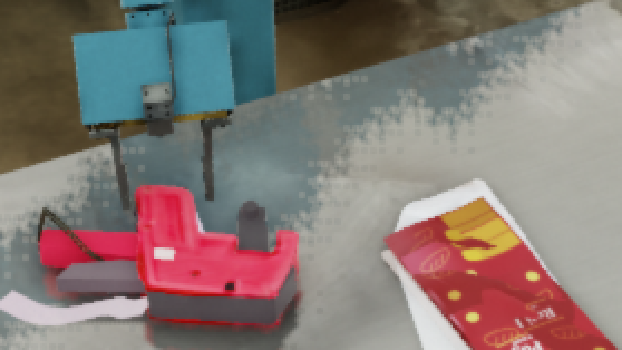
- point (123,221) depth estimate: 149 cm
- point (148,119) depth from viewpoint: 139 cm
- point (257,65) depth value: 209 cm
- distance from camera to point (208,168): 144 cm
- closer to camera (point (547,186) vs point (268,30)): point (547,186)
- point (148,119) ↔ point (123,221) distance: 14 cm
